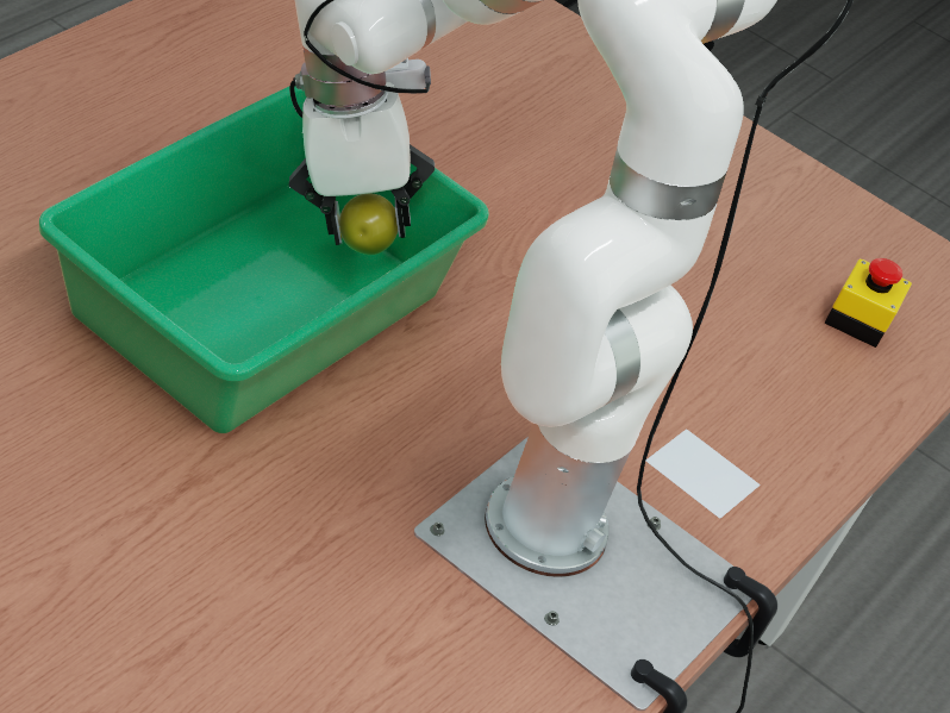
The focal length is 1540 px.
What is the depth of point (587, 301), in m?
1.216
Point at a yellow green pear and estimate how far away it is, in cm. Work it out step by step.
Position in the image: (360, 216)
Edge pixels: (339, 223), (396, 223)
Size in pixels = 396 - 339 = 57 px
Physical size ≈ 6.1 cm
Depth = focal length × physical size / size in pixels = 1540 × 6.1 / 57 = 164.8 cm
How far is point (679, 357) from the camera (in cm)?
134.9
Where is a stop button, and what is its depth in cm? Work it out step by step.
Position in the image: (873, 292)
Edge pixels: (851, 335), (890, 260)
Size in pixels = √((890 - 851)² + (335 - 260)²) = 85 px
Physical size ≈ 9.6 cm
Depth = focal length × physical size / size in pixels = 1540 × 9.6 / 85 = 173.9 cm
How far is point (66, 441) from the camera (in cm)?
154.9
